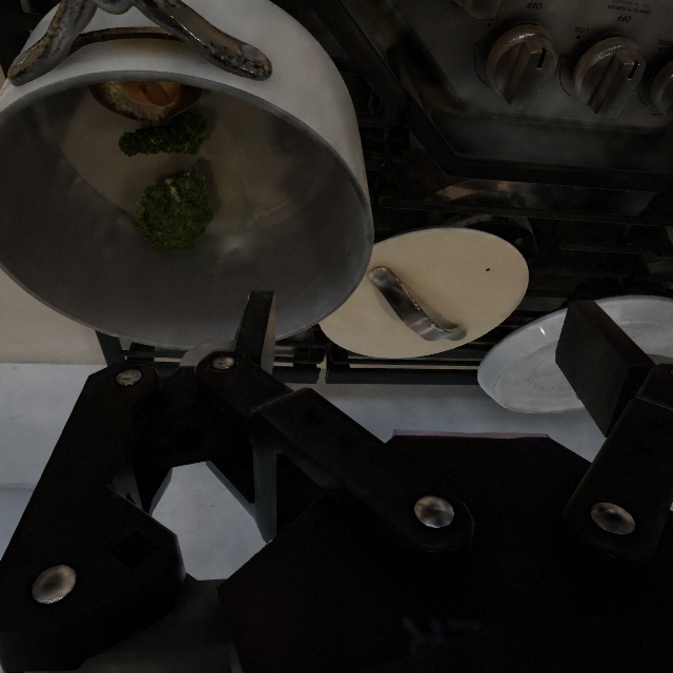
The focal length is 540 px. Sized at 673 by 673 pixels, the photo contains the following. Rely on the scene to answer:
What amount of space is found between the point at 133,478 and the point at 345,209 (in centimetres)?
27.7

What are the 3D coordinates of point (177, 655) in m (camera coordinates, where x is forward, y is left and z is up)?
(0.071, 0.021, -0.042)

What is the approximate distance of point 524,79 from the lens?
33.4 cm

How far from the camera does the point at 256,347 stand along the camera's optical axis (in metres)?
0.126

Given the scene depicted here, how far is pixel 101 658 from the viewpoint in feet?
0.230

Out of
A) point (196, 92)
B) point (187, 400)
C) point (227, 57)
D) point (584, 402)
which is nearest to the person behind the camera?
point (187, 400)

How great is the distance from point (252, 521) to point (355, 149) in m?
0.470

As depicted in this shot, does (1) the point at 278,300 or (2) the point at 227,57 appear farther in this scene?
(1) the point at 278,300

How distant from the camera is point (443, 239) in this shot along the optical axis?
0.443 metres

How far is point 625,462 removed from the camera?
8.6cm

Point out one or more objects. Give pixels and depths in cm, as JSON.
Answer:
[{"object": "hob grate", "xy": [613, 260], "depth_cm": 52.3}, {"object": "stove knob", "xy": [623, 68], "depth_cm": 33.5}, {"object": "broccoli sprig", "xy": [178, 135], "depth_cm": 30.4}, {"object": "cream pot lid", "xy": [412, 301], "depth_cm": 47.9}, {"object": "food", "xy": [169, 225], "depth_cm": 35.4}]

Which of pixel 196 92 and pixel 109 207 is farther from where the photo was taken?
pixel 109 207

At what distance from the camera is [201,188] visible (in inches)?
13.86

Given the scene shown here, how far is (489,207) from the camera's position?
1.414ft

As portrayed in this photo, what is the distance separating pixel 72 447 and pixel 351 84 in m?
0.382

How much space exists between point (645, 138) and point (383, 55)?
9.79 inches

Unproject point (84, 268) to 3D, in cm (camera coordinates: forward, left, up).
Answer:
(34.7, 16.1, 4.3)

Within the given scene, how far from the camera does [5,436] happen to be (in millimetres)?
619
